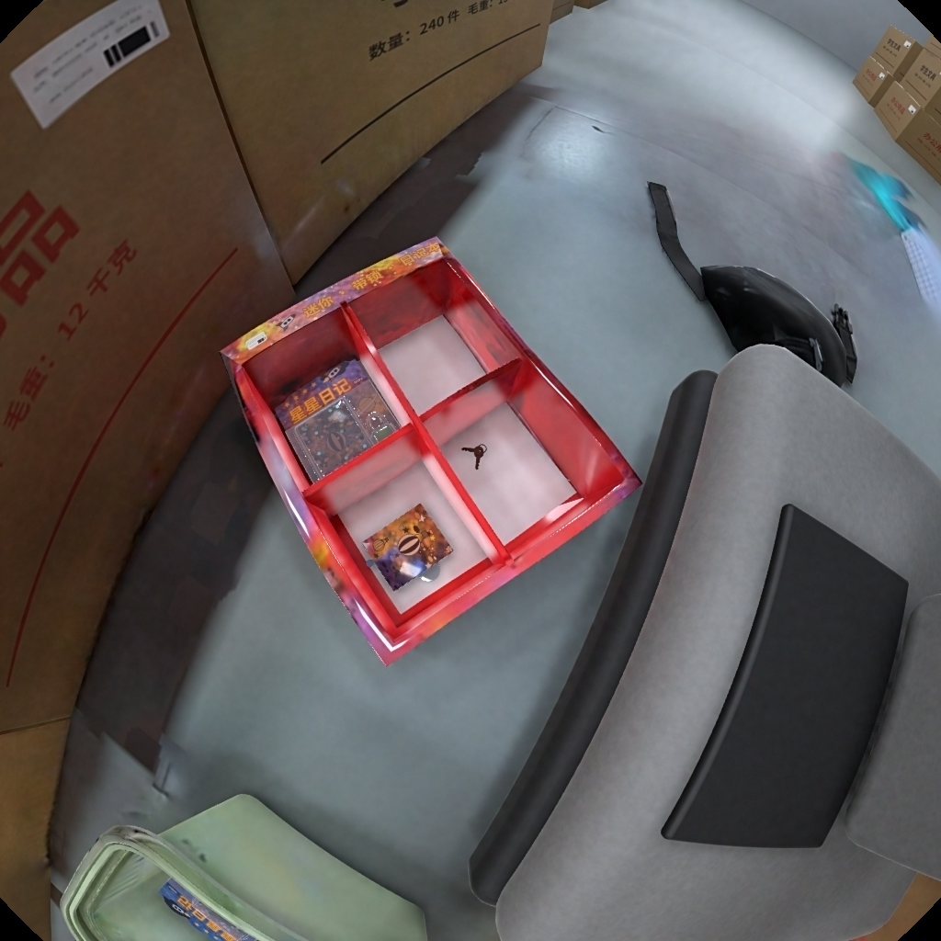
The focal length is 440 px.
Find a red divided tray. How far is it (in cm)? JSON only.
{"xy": [532, 509], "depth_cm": 40.5}
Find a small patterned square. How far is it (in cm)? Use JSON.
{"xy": [396, 554], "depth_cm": 38.1}
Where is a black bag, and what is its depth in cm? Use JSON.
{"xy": [811, 338], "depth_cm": 40.6}
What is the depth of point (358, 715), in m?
0.350
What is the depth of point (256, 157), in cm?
28.9
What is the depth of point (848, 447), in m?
0.224
